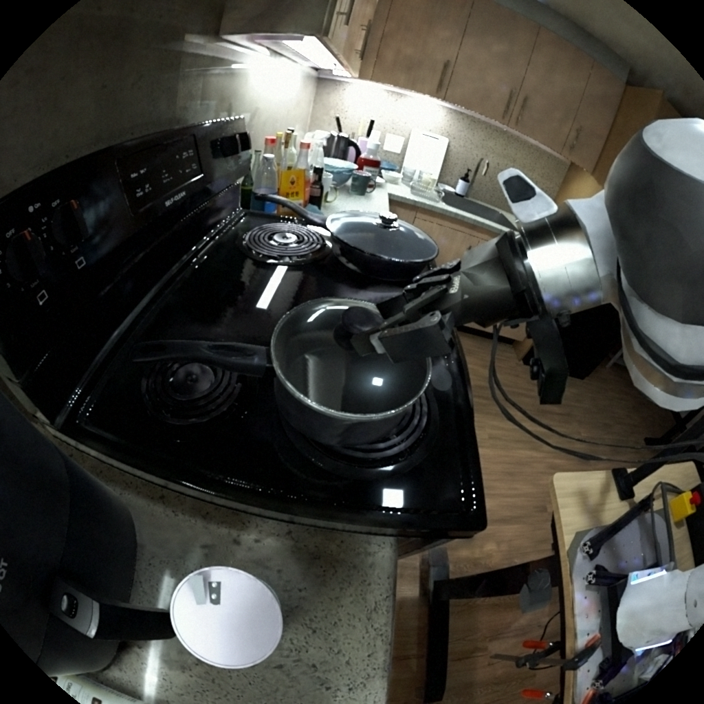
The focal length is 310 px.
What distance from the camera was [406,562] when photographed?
1.034 meters

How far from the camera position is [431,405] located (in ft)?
1.444

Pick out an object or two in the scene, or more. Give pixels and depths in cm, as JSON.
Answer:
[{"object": "frying pan", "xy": [366, 261], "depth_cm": 59.9}, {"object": "black container", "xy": [105, 516], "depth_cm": 20.2}]

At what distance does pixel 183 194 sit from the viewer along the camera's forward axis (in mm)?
447

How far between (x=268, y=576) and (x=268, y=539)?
0.048 meters

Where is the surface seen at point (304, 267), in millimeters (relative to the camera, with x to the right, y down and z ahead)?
(-102, -185, 644)

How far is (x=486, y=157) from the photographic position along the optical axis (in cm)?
156.4

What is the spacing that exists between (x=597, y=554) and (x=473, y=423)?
16.16 inches

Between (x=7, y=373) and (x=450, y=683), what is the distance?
1561mm

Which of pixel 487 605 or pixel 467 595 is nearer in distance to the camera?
pixel 467 595

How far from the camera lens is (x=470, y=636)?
802 millimetres

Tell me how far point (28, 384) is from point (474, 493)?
571 mm

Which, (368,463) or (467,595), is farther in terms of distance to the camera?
(467,595)

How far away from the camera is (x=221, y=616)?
15.2 cm

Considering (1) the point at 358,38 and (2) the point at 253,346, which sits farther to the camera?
(1) the point at 358,38

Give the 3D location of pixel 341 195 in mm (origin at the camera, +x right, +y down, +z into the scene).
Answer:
(-47, -690, 1233)

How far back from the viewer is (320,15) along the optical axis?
0.410 metres

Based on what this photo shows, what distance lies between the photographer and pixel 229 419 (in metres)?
0.357
